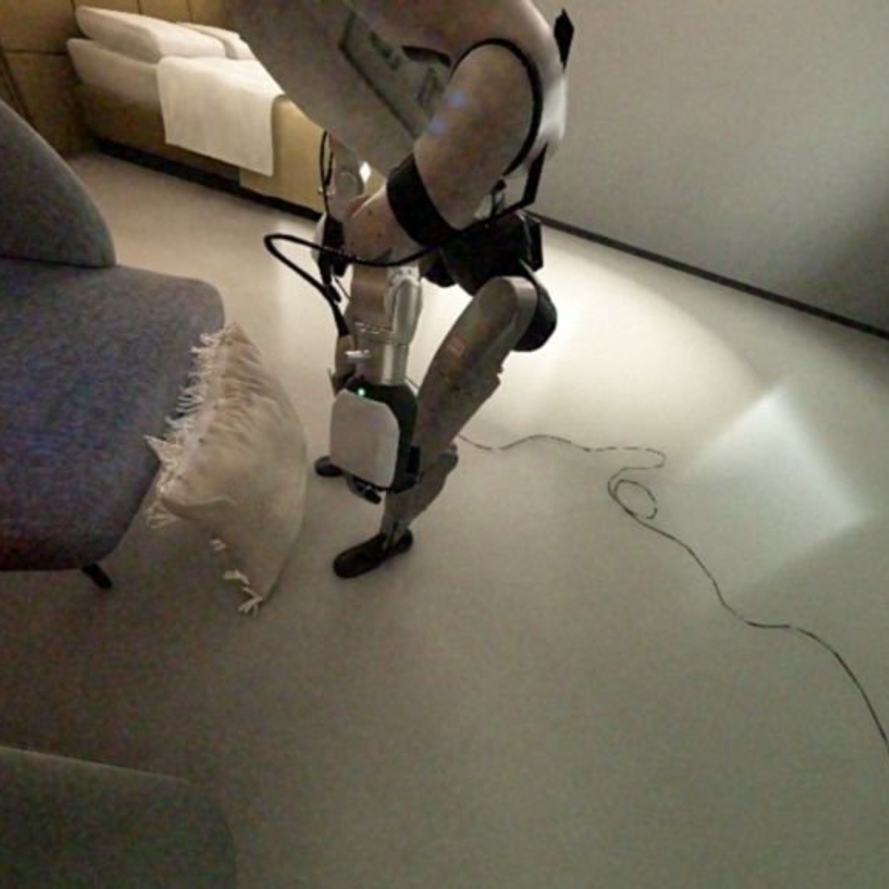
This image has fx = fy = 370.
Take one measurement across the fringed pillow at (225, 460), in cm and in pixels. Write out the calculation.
Physical size ~ 27.5 cm
Edge pixels: (167, 432), (305, 500)
Apparent size = sqrt((305 - 167)**2 + (500 - 432)**2) = 154 px
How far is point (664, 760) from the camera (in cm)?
78.5
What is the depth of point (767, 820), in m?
0.758
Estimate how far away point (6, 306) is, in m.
0.599
